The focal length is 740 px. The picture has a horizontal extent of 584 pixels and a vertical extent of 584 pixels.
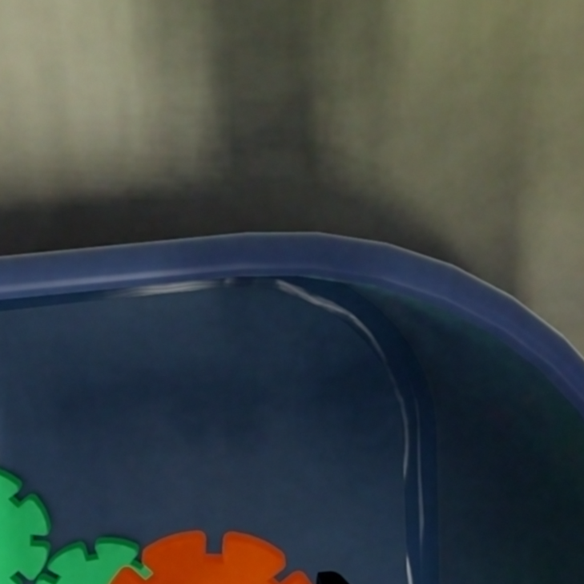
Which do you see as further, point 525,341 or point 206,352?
point 206,352

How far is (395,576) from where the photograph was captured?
0.165 metres

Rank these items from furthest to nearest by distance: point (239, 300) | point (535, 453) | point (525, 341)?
1. point (239, 300)
2. point (535, 453)
3. point (525, 341)

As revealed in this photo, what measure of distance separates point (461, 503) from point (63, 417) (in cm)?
8.2

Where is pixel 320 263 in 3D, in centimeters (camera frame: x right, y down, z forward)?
(0.3, -0.3, 7.9)

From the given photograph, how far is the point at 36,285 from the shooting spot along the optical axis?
7.6cm

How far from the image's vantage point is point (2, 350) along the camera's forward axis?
0.469 ft

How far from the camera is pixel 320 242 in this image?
80mm

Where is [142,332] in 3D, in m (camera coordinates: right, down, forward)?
(-0.030, 0.008, 0.145)

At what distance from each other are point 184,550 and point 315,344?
0.197 ft

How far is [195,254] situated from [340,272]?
0.016 metres

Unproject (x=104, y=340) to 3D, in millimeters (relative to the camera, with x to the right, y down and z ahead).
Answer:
(-38, 10, 145)

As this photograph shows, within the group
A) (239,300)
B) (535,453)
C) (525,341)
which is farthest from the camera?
(239,300)

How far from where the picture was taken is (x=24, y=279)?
7.6 centimetres

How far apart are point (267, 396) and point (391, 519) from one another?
4.0cm

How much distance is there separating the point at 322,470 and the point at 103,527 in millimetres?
49

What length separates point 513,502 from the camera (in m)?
0.125

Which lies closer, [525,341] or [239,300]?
[525,341]

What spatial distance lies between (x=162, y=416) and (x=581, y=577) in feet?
0.270

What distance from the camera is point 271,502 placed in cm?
15.7

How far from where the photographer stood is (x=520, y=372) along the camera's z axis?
9.3cm

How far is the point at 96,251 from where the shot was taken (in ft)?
0.257
